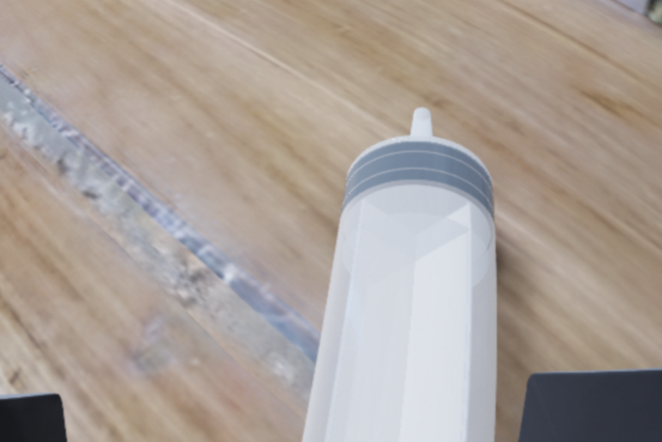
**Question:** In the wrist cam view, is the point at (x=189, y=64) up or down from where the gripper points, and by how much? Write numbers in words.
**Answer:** Seventy-three millimetres up

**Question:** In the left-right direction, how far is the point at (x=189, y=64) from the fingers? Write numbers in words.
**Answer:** Thirty-six millimetres to the left

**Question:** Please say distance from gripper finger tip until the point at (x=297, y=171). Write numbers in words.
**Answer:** One hundred fifty-six millimetres

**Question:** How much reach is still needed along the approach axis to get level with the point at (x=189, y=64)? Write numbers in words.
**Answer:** Two hundred three millimetres

